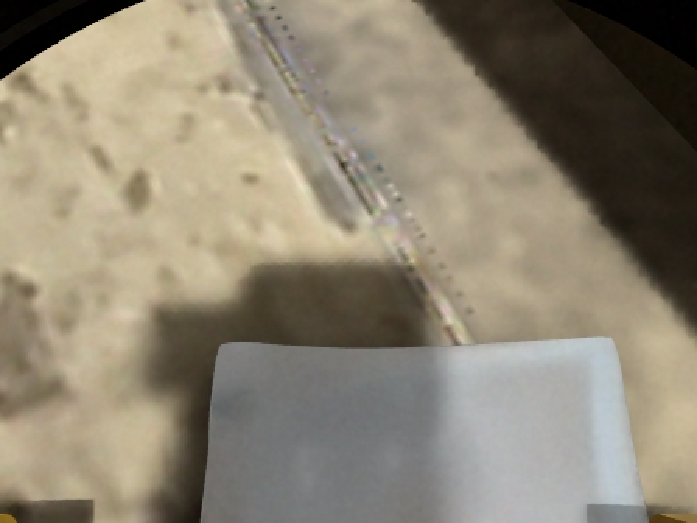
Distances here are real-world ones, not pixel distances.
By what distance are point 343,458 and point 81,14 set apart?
115 millimetres

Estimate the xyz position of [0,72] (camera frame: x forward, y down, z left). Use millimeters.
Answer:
(15, -5, 9)

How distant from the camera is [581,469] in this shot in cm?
11.5

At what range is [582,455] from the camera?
11.5 cm

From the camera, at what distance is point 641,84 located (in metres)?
0.17

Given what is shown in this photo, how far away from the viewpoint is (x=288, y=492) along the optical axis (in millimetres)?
118

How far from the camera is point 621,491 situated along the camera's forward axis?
0.11 metres

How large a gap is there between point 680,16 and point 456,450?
116 mm

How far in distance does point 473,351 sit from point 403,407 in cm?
1.9

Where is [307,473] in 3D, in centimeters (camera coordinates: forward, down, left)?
(11.9, 4.2, 0.8)

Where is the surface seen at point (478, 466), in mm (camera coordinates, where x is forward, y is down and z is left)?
(120, 41, -26)

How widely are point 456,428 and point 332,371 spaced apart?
0.093ft

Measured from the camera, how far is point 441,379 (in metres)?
0.13

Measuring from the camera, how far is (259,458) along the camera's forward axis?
0.12 m

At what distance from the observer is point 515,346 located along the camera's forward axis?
0.415 feet

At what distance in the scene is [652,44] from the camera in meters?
0.16
